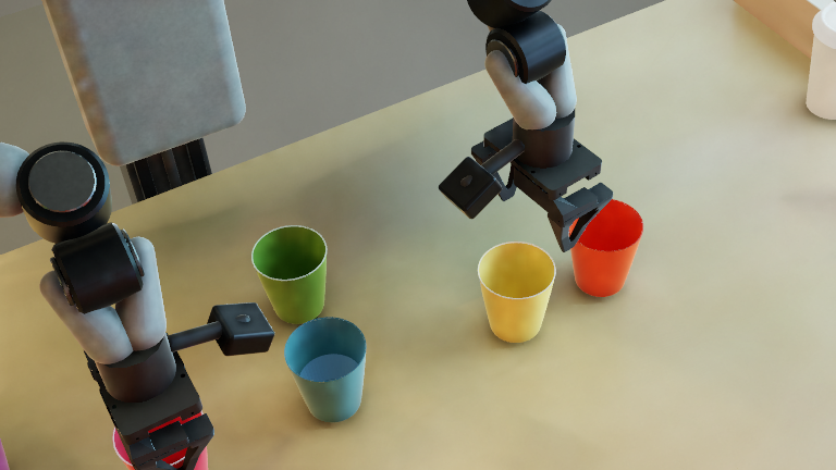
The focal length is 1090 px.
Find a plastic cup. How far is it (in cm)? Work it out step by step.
Location: (309, 349)
Edge pixels: (310, 320), (355, 411)
Span in the image = √((355 - 310)² + (411 - 320)²) = 102 px
Actual span ≈ 10.0 cm
Depth = focal length · actual span / span in the image = 1090 · 10.0 / 102 = 106.9 cm
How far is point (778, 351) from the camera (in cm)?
110.9
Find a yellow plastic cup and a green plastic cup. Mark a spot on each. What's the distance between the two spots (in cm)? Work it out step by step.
Yellow plastic cup: pixel (514, 304), depth ≈ 107.0 cm
Green plastic cup: pixel (287, 271), depth ≈ 118.5 cm
Gap across the image ≈ 23.8 cm
Depth gap = 118.5 - 107.0 = 11.5 cm
Distance = √(gap across the image² + depth gap²) = √(23.8² + 11.5²) = 26.4 cm
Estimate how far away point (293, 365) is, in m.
1.057
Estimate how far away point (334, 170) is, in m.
1.333
